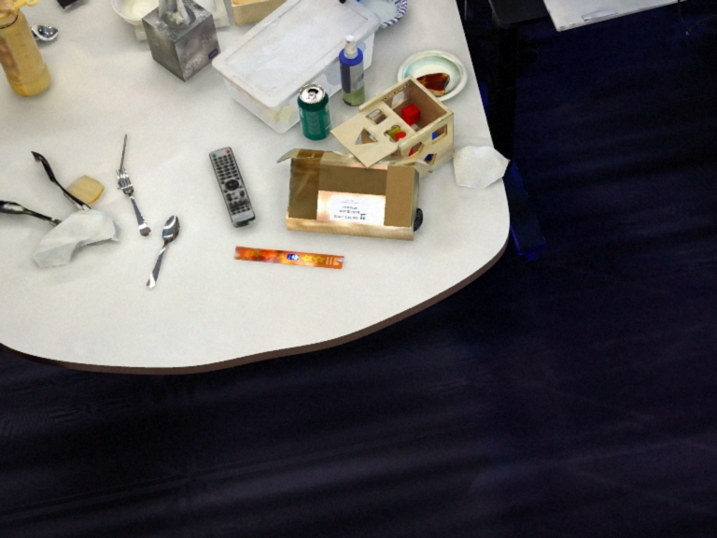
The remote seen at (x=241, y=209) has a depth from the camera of two hundred fifty-one centimetres.
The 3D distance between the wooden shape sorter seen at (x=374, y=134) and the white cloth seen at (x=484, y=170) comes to twenty-five centimetres.
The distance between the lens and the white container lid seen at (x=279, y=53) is two hundred sixty-two centimetres.
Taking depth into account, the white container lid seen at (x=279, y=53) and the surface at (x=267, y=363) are ninety-two centimetres apart.
